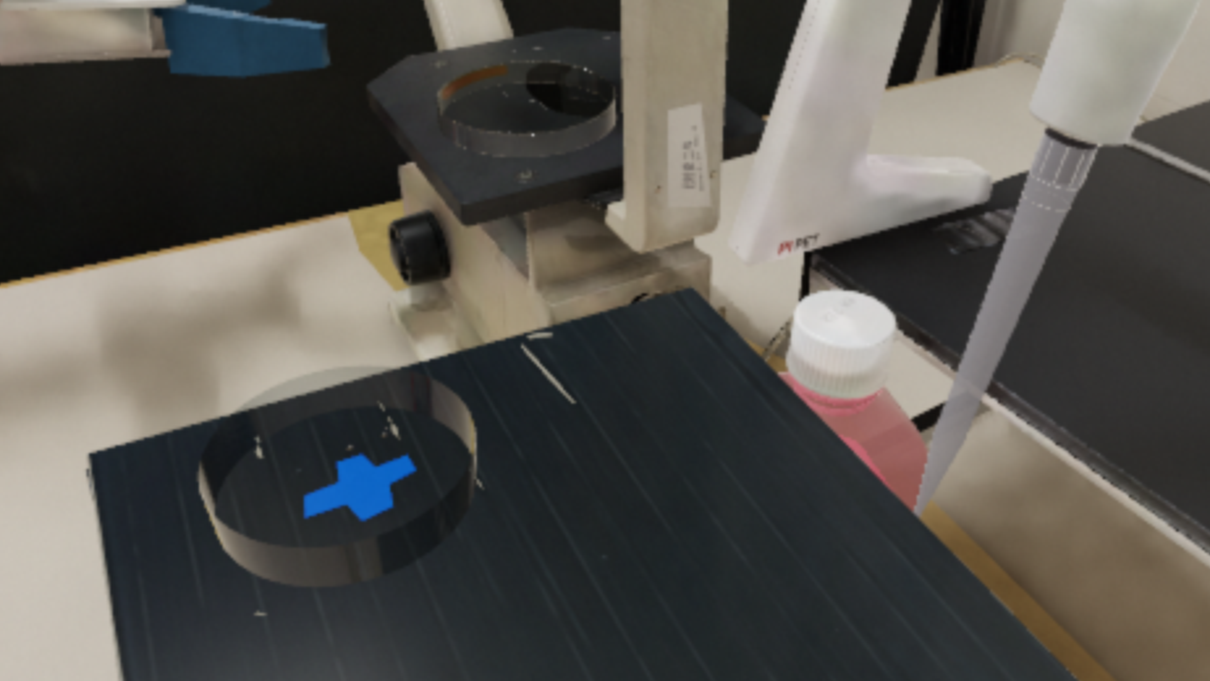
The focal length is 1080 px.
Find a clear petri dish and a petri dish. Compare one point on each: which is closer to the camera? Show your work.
Clear petri dish: at (349, 485), depth ≈ 37.6 cm
Petri dish: at (488, 103), depth ≈ 56.0 cm
Depths: 37.6 < 56.0
Closer to the camera: clear petri dish
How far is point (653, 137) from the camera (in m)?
0.47
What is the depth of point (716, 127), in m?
0.48
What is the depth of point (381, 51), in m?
0.92
